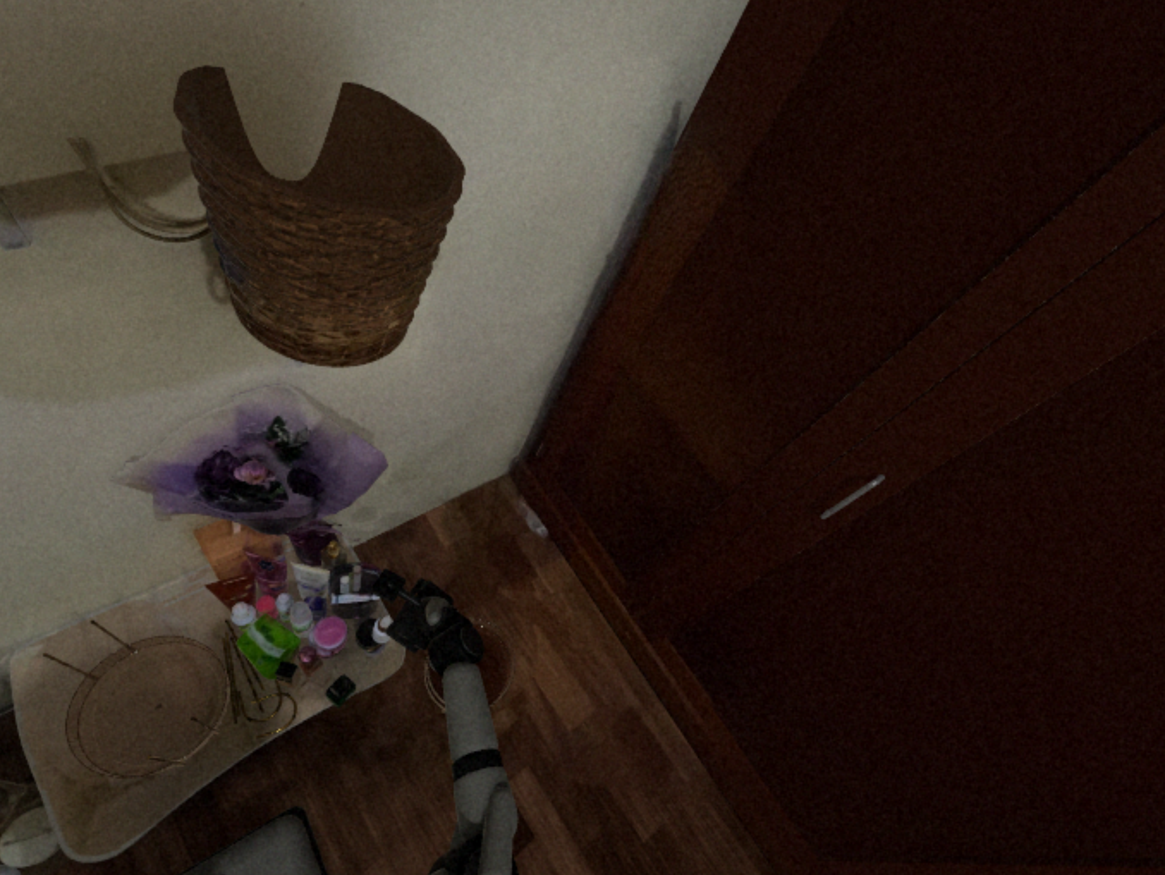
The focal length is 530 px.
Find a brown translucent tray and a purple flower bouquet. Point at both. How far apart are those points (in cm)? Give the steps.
Brown translucent tray: at (148, 709), depth ≈ 99.1 cm
Purple flower bouquet: at (251, 449), depth ≈ 90.6 cm
Offset in the image plane ≈ 54.0 cm
Depth offset = 99.1 - 90.6 = 8.5 cm
Distance = √(offset in the image plane² + depth offset²) = √(54.0² + 8.5²) = 54.7 cm
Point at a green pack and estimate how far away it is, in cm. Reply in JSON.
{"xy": [267, 643], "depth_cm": 104.4}
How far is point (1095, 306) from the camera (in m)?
0.641
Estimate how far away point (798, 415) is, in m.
0.987
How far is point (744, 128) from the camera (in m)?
0.884
